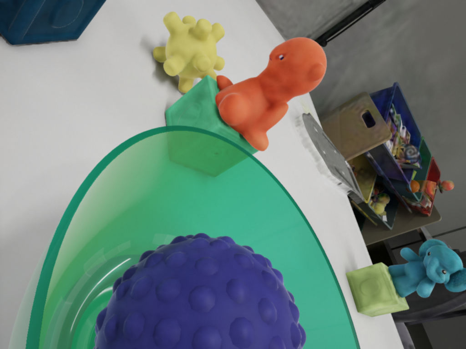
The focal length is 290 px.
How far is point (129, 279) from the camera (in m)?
0.106
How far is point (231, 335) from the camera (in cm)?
8.6
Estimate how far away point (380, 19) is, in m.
1.139
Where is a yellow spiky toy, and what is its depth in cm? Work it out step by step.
Pixel: (185, 37)
Edge pixels: (179, 90), (199, 19)
Size in pixels = sqrt((199 - 179)^2 + (90 - 19)^2) = 74 px
Real size ≈ 6.9 cm
Distance from the camera = focal length * real size / size in pixels = 290 * 6.9 / 74 = 27.0 cm
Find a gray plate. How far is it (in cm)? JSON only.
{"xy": [313, 137], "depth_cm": 59.6}
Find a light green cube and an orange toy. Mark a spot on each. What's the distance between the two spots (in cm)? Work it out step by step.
Light green cube: at (373, 301), depth ≈ 38.3 cm
Orange toy: at (261, 107), depth ≈ 20.9 cm
Difference in the image plane ≈ 27.6 cm
Depth difference = 38.3 - 20.9 = 17.4 cm
Total distance = sqrt(difference in the image plane^2 + depth difference^2) = sqrt(27.6^2 + 17.4^2) = 32.6 cm
